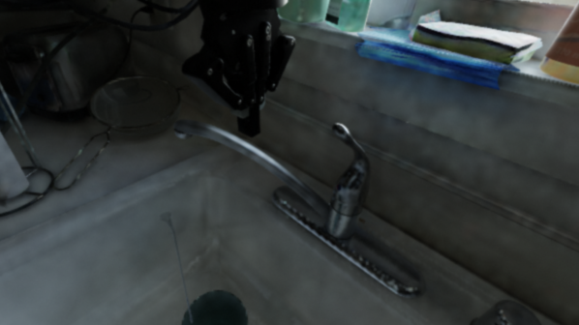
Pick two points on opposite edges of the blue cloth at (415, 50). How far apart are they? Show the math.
Physical size ≈ 15.8 cm
Edges: (361, 37), (500, 71)
Size in pixels = √((500 − 361)² + (71 − 37)²) = 143 px
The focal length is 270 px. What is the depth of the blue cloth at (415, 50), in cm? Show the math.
Depth = focal length × physical size / size in pixels = 270 × 15.8 / 143 = 29.8 cm
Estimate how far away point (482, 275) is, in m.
0.385
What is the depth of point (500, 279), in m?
0.377
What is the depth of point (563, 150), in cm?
29.0
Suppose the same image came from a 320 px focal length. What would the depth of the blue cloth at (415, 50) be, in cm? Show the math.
Depth = focal length × physical size / size in pixels = 320 × 15.8 / 143 = 35.4 cm
